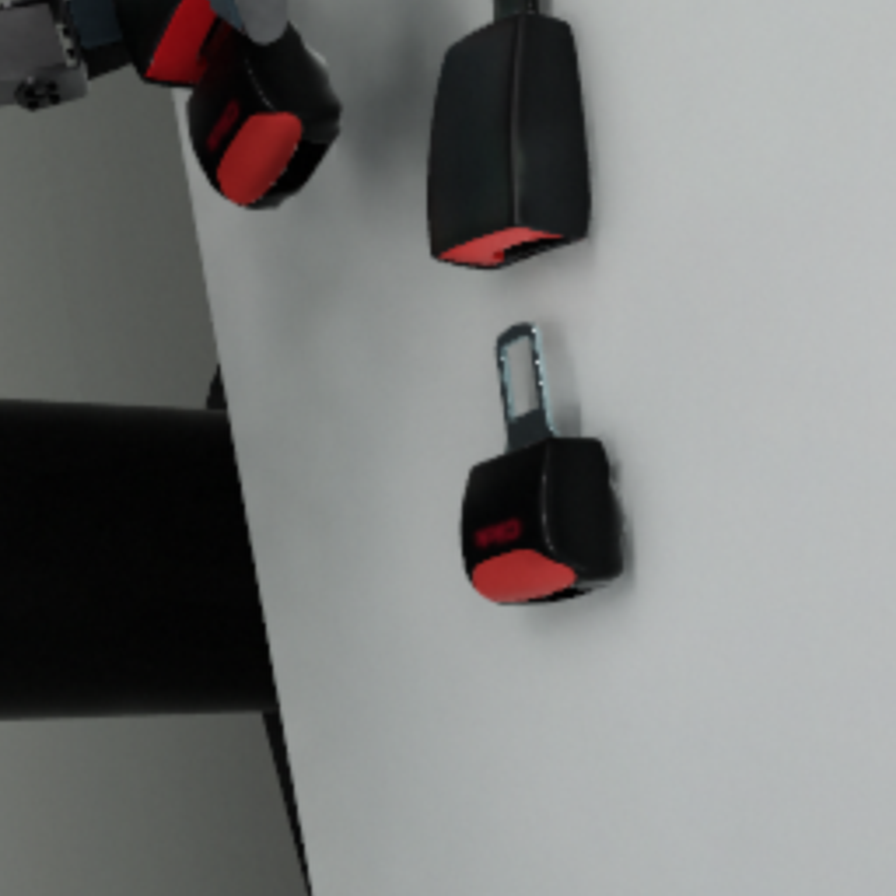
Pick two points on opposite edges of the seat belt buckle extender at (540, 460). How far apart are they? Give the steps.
Actual span ≈ 8.7 cm
Endpoints: (540, 333), (540, 605)
Span in pixels = 605 - 333 = 272 px
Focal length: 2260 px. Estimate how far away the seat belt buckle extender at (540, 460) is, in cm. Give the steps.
Depth = focal length · actual span / span in pixels = 2260 · 8.7 / 272 = 72.3 cm
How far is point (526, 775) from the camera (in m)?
0.738
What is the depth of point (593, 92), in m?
0.722
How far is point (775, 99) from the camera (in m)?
0.654
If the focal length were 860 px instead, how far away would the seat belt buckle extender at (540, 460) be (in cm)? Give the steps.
Depth = focal length · actual span / span in pixels = 860 · 8.7 / 272 = 27.5 cm
